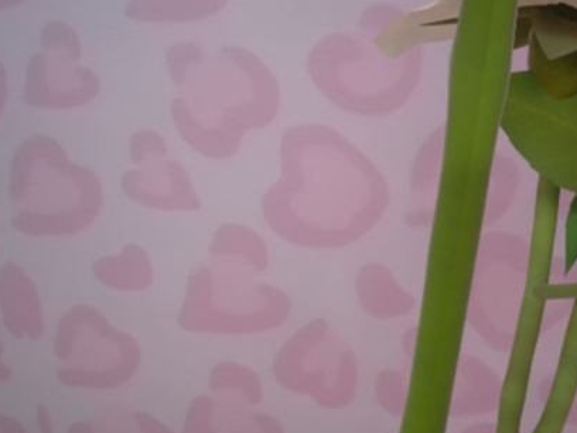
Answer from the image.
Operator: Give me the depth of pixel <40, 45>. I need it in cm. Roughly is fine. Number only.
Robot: 43
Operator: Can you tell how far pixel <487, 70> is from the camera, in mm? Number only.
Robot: 59
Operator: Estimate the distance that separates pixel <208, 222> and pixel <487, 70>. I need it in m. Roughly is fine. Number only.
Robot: 0.40
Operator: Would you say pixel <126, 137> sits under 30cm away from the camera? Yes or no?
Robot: No.
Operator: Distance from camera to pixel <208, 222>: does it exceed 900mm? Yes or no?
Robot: No.
